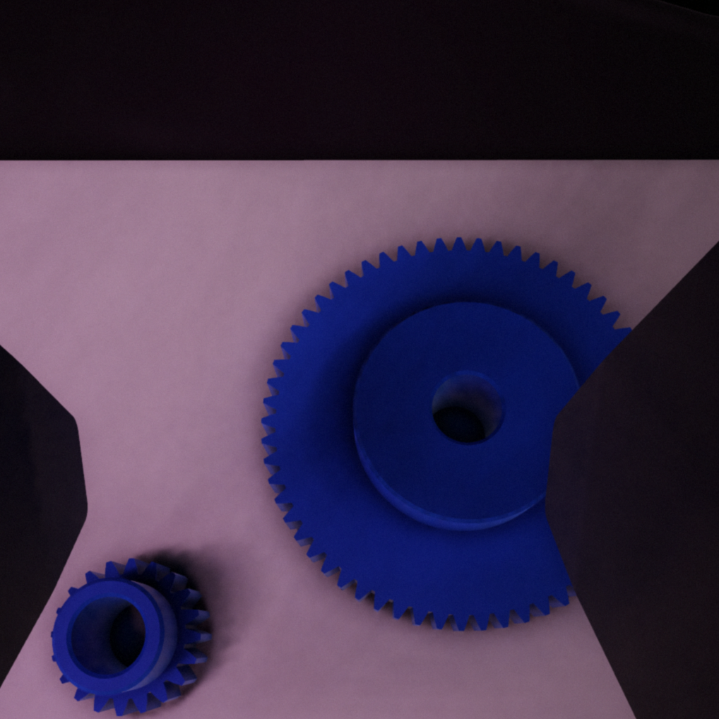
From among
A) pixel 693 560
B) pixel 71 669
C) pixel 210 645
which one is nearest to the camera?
pixel 693 560

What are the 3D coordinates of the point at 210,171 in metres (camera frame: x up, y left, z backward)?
(0.034, 0.027, -0.168)

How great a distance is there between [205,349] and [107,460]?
2.5 cm

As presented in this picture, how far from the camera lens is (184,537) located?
0.487 ft

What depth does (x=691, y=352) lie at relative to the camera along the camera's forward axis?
0.06 m

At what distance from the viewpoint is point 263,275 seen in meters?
0.16

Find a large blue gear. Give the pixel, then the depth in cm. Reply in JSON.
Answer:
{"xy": [379, 366], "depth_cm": 13.6}

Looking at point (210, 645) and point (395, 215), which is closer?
point (210, 645)

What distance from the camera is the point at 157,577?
13.8 centimetres

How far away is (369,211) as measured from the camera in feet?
0.54

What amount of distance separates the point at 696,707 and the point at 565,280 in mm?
96

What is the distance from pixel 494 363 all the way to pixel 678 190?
0.06 metres

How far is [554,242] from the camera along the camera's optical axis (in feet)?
0.54

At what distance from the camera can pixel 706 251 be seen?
16.2cm

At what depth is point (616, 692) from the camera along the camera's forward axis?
0.14 meters

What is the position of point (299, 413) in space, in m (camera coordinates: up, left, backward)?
(-0.008, 0.009, -0.144)

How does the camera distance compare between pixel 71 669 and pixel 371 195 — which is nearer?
pixel 71 669

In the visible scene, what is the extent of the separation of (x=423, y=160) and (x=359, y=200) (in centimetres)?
1.4

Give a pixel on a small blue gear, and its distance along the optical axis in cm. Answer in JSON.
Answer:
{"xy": [121, 683], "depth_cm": 12.3}
